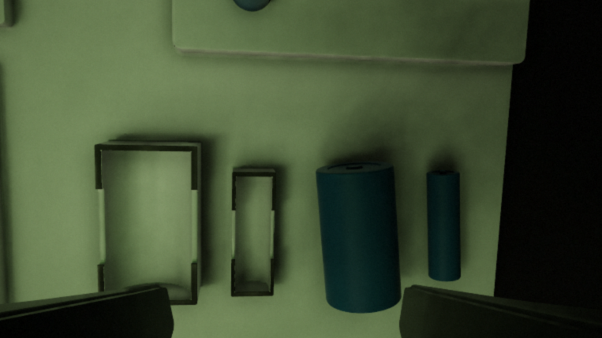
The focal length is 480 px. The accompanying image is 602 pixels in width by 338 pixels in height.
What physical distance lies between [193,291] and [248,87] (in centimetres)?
8.9

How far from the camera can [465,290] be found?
0.24 metres

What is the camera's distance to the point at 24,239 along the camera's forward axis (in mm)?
208

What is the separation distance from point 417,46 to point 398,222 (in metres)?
0.08

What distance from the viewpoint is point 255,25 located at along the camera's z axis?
7.65 inches

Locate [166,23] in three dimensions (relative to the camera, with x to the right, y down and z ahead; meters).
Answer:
(-0.056, -0.061, 0.203)

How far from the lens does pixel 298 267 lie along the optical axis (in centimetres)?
22.4

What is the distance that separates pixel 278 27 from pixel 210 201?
0.08m

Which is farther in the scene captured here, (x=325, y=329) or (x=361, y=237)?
(x=325, y=329)

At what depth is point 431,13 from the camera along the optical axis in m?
0.20

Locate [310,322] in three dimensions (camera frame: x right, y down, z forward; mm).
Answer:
(4, 73, 229)

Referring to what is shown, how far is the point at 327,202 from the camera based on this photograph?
0.20 m

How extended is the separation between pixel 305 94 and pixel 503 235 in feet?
0.40

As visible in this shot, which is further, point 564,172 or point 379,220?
point 564,172

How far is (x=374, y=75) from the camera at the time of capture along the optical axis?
217 mm

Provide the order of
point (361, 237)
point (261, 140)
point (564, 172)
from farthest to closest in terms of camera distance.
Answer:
point (564, 172)
point (261, 140)
point (361, 237)

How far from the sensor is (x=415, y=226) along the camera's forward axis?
229mm
